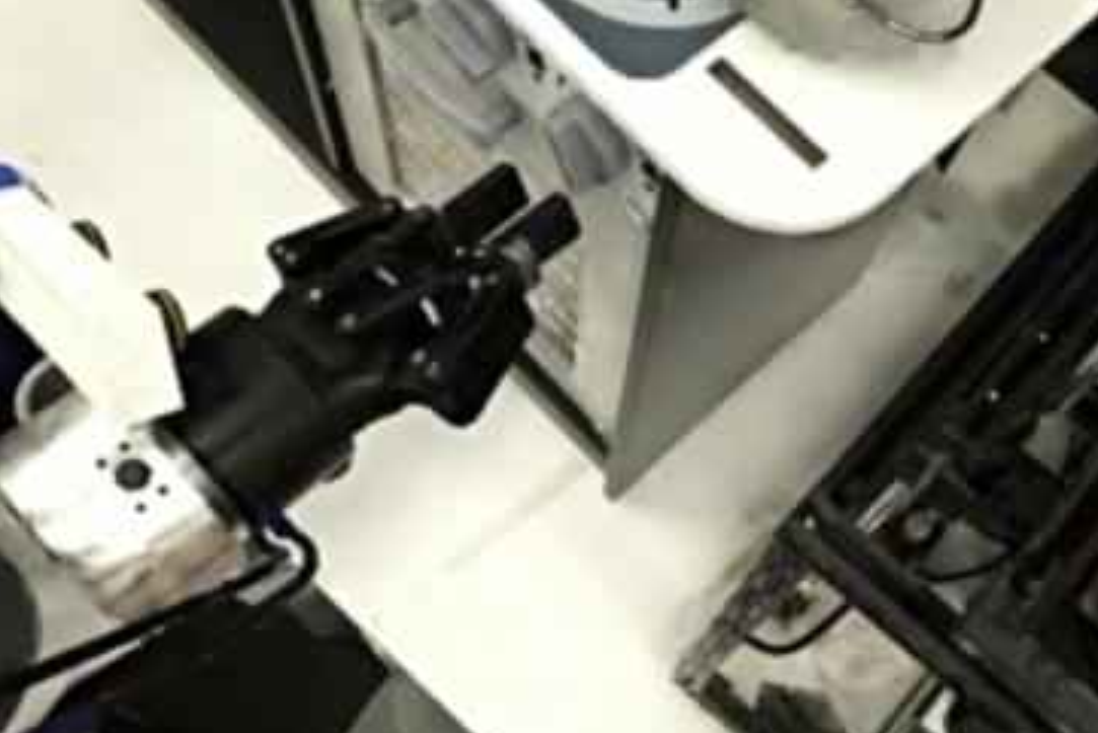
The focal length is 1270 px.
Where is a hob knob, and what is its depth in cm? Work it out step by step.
Position in the image: (573, 120)
Opposite edges: (563, 97), (605, 181)
Size in pixels = sqrt((605 - 563)^2 + (181 - 97)^2) = 94 px
True size: about 3.9 cm
Distance = focal length * true size / size in pixels = 1270 * 3.9 / 94 = 52.7 cm
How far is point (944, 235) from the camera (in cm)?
108.3
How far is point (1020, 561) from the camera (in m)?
0.45
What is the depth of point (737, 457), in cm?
99.4
